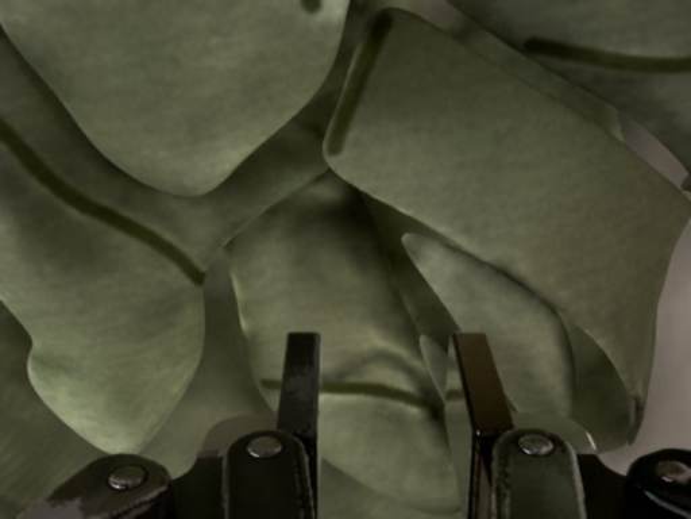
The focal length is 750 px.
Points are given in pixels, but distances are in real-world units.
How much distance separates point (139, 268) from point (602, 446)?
0.155m

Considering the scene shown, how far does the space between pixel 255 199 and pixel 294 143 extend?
18 millimetres

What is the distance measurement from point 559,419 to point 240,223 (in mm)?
95

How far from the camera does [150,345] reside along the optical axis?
18.3 centimetres

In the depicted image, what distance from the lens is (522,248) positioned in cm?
16.2

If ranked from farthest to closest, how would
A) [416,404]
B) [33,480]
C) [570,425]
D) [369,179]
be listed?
1. [33,480]
2. [416,404]
3. [369,179]
4. [570,425]

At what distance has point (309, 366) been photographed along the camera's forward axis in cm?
13.6

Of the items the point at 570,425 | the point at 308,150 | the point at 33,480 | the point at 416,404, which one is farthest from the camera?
the point at 33,480

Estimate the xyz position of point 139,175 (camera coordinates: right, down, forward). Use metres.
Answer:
(-0.045, -0.019, 0.166)

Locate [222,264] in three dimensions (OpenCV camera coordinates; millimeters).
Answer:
(-37, 1, 223)

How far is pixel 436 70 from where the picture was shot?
15.2 centimetres

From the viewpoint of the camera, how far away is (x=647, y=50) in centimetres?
15.6

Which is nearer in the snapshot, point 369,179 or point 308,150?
point 369,179

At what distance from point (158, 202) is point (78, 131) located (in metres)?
0.025

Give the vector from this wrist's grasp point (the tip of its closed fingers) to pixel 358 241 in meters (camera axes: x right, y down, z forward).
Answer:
(-0.005, -0.028, 0.037)

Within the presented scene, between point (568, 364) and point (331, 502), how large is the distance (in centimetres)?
10.9

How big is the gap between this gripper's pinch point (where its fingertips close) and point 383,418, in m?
0.061

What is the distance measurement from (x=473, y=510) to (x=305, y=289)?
0.286 feet

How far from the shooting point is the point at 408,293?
225 millimetres

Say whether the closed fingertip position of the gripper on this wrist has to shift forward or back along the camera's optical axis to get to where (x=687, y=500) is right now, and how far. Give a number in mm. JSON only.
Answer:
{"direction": "back", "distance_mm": 58}

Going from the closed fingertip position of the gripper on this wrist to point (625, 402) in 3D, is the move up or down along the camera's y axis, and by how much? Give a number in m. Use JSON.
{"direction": "down", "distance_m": 0.021}

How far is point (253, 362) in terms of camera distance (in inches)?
8.28

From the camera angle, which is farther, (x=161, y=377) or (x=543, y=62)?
(x=161, y=377)

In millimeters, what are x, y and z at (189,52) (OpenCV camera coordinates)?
(-30, -39, 143)

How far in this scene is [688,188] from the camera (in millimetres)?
188

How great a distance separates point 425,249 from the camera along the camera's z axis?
0.564 ft

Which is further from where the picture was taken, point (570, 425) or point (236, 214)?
point (236, 214)
